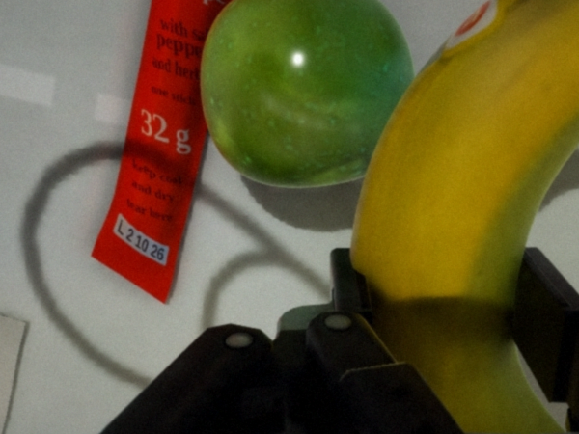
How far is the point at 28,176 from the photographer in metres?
0.273

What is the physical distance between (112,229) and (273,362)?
165 millimetres

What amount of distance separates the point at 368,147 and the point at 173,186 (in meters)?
0.092

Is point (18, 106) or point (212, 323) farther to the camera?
point (212, 323)

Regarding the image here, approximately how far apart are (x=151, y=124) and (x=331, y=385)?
0.551 feet

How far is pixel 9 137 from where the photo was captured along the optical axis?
10.56 inches

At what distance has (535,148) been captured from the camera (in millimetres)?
133

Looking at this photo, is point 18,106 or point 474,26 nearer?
point 474,26

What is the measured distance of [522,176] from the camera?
0.442 ft

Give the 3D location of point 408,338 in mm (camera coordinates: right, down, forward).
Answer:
(26, 26, 146)

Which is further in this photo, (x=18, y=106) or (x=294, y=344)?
(x=18, y=106)

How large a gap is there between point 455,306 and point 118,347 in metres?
0.198

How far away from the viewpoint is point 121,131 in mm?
268

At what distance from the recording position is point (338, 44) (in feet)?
0.633

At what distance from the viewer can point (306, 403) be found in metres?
0.120

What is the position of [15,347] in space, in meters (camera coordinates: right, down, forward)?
(-0.119, 0.057, 0.295)

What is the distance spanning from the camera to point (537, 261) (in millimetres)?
155
